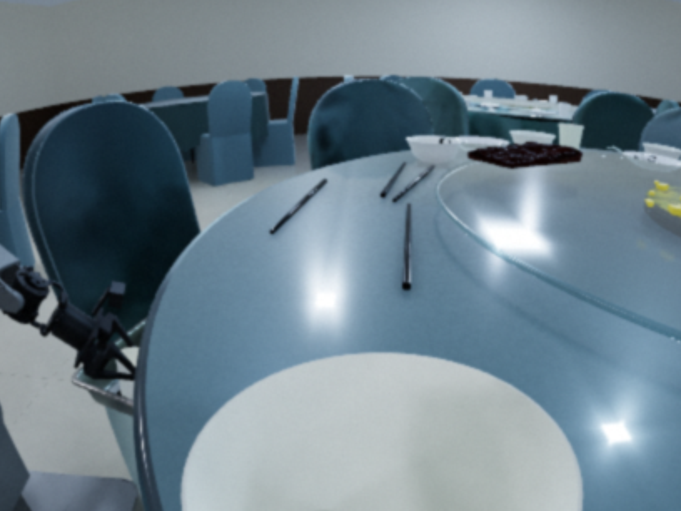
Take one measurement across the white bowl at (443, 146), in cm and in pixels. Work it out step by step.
Real size: about 9.3 cm
Edge pixels: (411, 149), (457, 149)
Size in pixels = 457 - 411 = 46 px
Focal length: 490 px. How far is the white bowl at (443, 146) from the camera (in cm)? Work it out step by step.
Distance = focal length * real size / size in pixels = 490 * 9.3 / 46 = 99.1 cm
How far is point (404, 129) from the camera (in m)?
1.51
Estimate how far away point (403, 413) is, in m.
0.11
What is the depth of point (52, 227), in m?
0.72
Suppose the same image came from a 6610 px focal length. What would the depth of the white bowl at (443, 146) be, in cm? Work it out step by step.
Distance = focal length * real size / size in pixels = 6610 * 9.3 / 46 = 1336.4 cm
